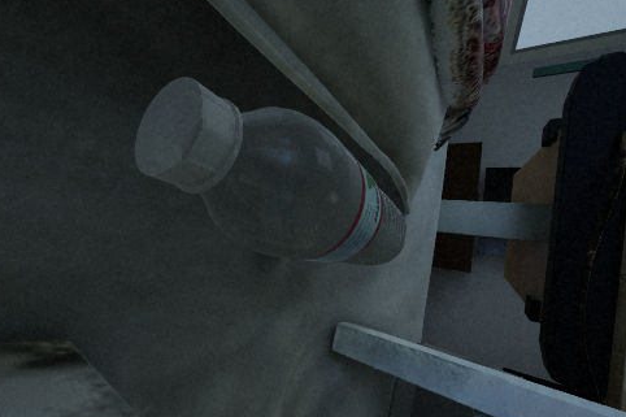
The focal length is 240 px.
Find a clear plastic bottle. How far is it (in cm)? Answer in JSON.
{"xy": [296, 178], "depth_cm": 8.0}
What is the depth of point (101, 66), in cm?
9.8
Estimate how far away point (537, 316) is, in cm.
77.0
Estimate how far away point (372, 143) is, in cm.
13.0
